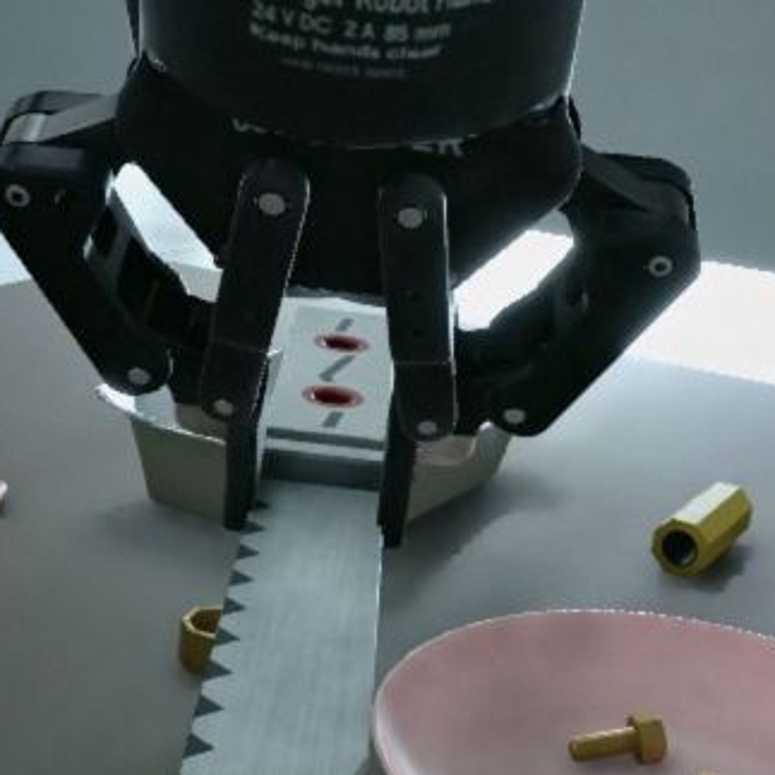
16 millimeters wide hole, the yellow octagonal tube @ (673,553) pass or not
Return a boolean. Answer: False
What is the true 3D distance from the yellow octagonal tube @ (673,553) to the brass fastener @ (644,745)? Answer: Around 205 millimeters.
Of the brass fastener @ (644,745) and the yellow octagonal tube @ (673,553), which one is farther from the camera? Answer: The yellow octagonal tube.
